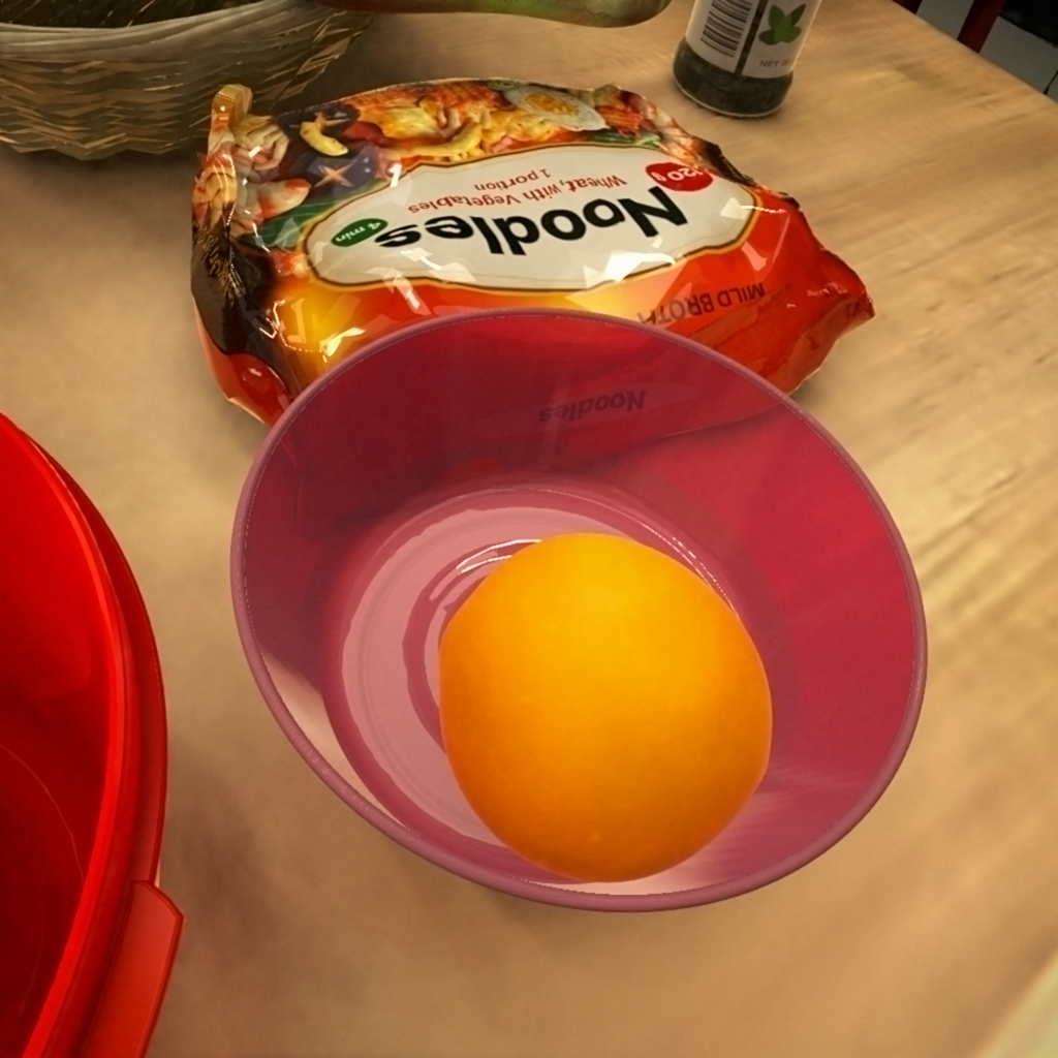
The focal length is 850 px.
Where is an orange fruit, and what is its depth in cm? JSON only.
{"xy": [580, 728], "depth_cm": 11.8}
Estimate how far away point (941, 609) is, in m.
0.211
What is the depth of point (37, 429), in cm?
19.7
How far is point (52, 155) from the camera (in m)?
0.255
